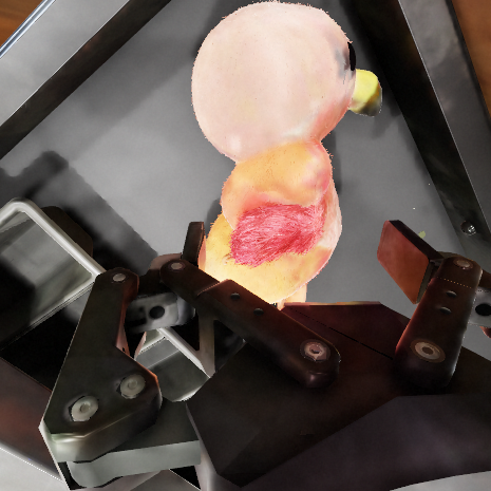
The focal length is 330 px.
Question: Sideways, where's the spot at (1, 269) compared to the fingertips, in centimetres?
Answer: Left by 20.9 cm

Question: Sideways, where's the spot at (13, 89) compared to the fingertips, in centimetres?
Answer: Left by 13.3 cm

Question: Q: how far are the fingertips from the spot at (302, 57), in centimetres?
Answer: 7.7 cm

